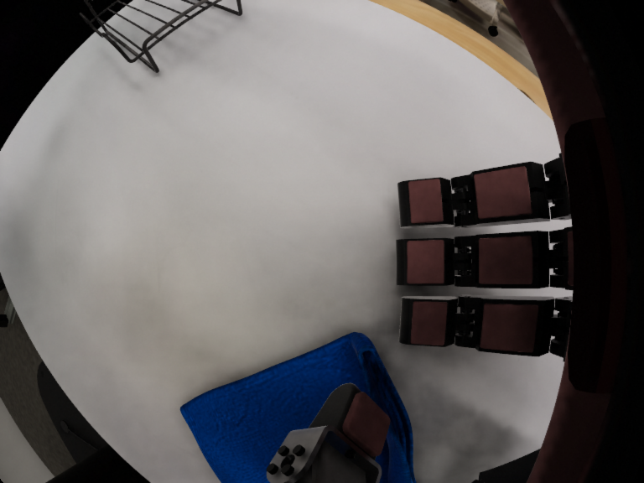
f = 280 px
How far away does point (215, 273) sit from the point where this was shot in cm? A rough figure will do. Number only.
17
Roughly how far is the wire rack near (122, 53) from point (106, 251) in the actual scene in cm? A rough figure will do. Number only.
17
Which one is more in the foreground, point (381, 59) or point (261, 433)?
point (261, 433)
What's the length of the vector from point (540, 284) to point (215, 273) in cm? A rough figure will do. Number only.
18
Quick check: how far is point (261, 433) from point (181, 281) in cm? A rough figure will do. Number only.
11
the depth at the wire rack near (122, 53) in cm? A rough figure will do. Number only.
15
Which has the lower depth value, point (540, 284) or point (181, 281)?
point (540, 284)
